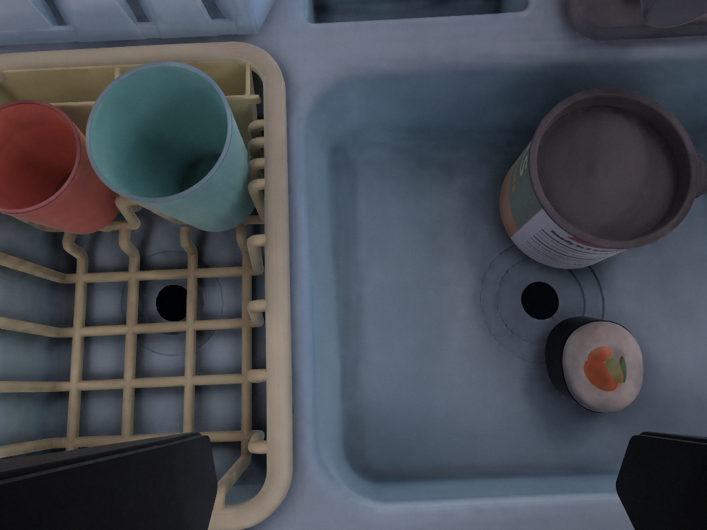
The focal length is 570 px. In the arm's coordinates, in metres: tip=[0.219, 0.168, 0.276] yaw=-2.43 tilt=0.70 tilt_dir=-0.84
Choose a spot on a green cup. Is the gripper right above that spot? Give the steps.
Green cup: at (157, 137)
Going straight down, the gripper lands at: (380, 403)
Offset right in the image ~ -0.092 m
Offset up in the image ~ 0.107 m
Image right, in the arm's axes = (cos(yaw), sin(yaw)) = (cos(-2.43), sin(-2.43)) = (-0.757, -0.653)
Image up, in the arm's axes = (-sin(yaw), cos(yaw)) = (0.653, -0.757)
Move = offset right * image right + offset up * image up = -0.092 * (-0.757, -0.653) + 0.107 * (0.653, -0.757) = (0.140, -0.021) m
New position = tip + move = (0.219, 0.168) + (0.140, -0.021) = (0.359, 0.147) m
Distance to move = sqrt(0.140**2 + (-0.021)**2) = 0.142 m
Lined up (within 0.02 m)? 0.142 >= 0.02, so no
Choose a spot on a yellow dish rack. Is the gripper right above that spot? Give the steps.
Yellow dish rack: at (56, 80)
Going straight down, the gripper lands at: (380, 403)
Offset right in the image ~ -0.136 m
Offset up in the image ~ 0.133 m
Image right, in the arm's axes = (cos(yaw), sin(yaw)) = (cos(-2.43), sin(-2.43)) = (-0.757, -0.653)
Image up, in the arm's axes = (-sin(yaw), cos(yaw)) = (0.653, -0.757)
Move = offset right * image right + offset up * image up = -0.136 * (-0.757, -0.653) + 0.133 * (0.653, -0.757) = (0.190, -0.012) m
New position = tip + move = (0.219, 0.168) + (0.190, -0.012) = (0.409, 0.156) m
Distance to move = sqrt(0.190**2 + (-0.012)**2) = 0.190 m
Lined up (within 0.02 m)? 0.190 >= 0.02, so no
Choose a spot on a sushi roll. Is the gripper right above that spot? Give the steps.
Sushi roll: at (613, 377)
Going straight down, the gripper lands at: (380, 403)
Offset right in the image ~ 0.093 m
Offset up in the image ~ 0.013 m
Image right, in the arm's axes = (cos(yaw), sin(yaw)) = (cos(-2.43), sin(-2.43)) = (-0.757, -0.653)
Image up, in the arm's axes = (-sin(yaw), cos(yaw)) = (0.653, -0.757)
Move = offset right * image right + offset up * image up = 0.093 * (-0.757, -0.653) + 0.013 * (0.653, -0.757) = (-0.062, -0.071) m
New position = tip + move = (0.219, 0.168) + (-0.062, -0.071) = (0.157, 0.097) m
Distance to move = sqrt((-0.062)**2 + (-0.071)**2) = 0.094 m
Lined up (within 0.02 m)? 0.094 >= 0.02, so no
